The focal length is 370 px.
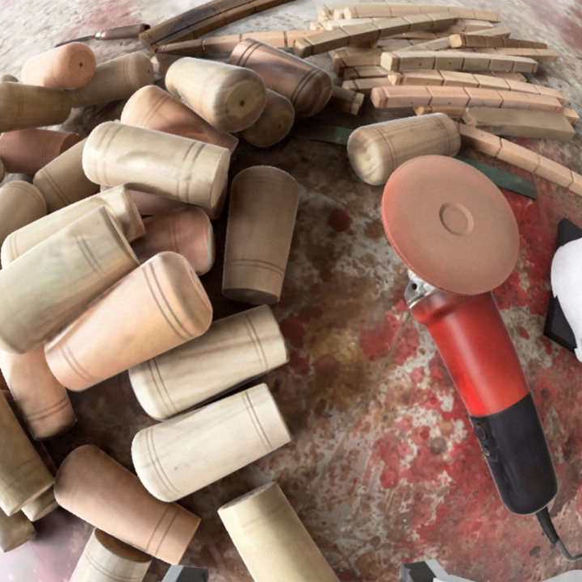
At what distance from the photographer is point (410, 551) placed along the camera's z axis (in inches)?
11.04

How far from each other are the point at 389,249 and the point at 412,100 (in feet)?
0.715

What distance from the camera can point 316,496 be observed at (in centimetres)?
30.0

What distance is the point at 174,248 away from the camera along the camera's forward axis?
1.028 ft

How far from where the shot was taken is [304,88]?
38.1 cm

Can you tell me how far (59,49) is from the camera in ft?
1.132

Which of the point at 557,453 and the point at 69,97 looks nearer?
the point at 557,453

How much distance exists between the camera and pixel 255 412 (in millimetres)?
274

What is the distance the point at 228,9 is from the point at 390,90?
1.170 ft

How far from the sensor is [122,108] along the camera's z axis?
459 millimetres

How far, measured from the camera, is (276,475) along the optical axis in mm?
306

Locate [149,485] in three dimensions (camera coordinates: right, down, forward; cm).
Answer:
(-11.0, 14.9, 24.4)

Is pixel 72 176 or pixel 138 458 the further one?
pixel 72 176

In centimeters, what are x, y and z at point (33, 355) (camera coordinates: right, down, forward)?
(-24.7, 5.7, 29.2)

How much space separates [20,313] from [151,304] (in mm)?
98

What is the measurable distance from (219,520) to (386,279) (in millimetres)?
288

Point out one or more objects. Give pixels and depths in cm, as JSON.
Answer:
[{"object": "chisel", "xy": [141, 28], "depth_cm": 50.2}, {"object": "grooved stick", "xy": [437, 57], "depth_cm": 43.1}, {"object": "wooden leg", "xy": [26, 98], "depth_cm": 33.3}, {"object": "angle grinder", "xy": [474, 236], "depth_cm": 27.4}]

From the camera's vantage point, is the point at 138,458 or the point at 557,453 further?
the point at 557,453
